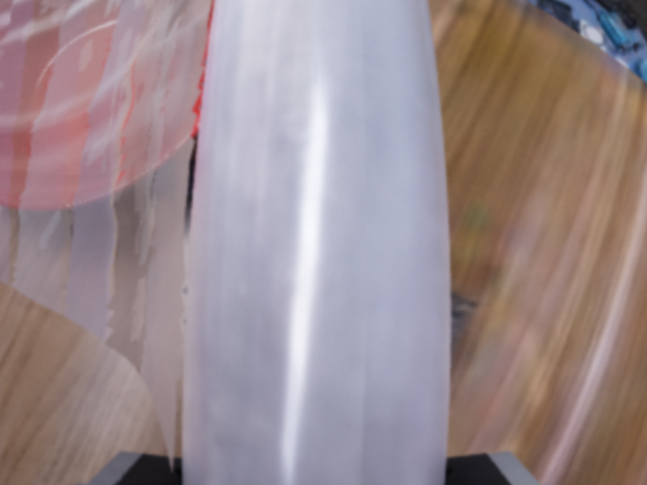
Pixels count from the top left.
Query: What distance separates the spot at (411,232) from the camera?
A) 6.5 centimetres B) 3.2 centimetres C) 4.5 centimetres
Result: A
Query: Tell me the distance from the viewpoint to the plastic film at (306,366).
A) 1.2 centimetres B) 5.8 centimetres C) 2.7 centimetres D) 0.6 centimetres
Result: B
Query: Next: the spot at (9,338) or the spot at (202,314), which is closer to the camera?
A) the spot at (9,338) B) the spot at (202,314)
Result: B
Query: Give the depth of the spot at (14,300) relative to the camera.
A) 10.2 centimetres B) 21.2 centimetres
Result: B
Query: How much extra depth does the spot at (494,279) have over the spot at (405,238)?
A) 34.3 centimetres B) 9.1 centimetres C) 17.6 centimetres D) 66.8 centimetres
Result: C
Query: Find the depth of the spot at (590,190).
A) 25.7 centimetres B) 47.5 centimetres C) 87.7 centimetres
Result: A
